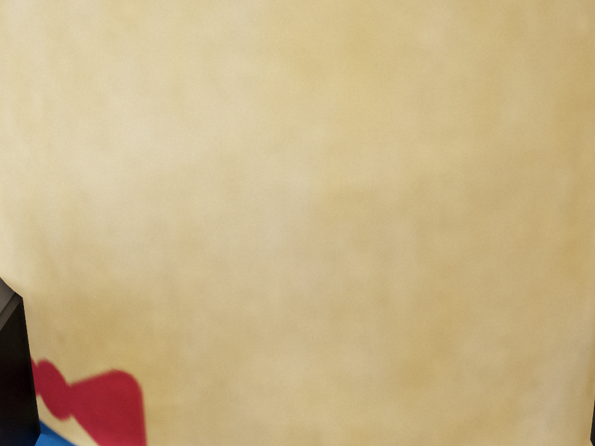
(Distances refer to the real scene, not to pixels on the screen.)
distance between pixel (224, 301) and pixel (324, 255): 1.4cm.
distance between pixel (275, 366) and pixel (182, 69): 3.7cm.
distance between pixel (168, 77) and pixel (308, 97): 1.6cm.
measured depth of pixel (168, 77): 10.6cm.
